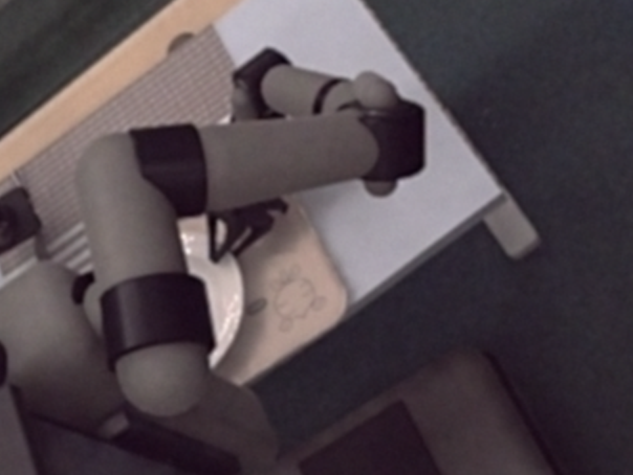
How far would I have to move to get from the surface at column 331, row 232 to the surface at column 429, row 376 in a straight line in meters? Leave out the unit. Answer: 0.47
If I'm looking through this camera, how far away is the surface at column 18, row 242 in meters? Leave out the unit. Answer: 1.71
Does the camera see the surface at column 331, row 232 at a greater distance than the surface at column 517, row 228? Answer: no
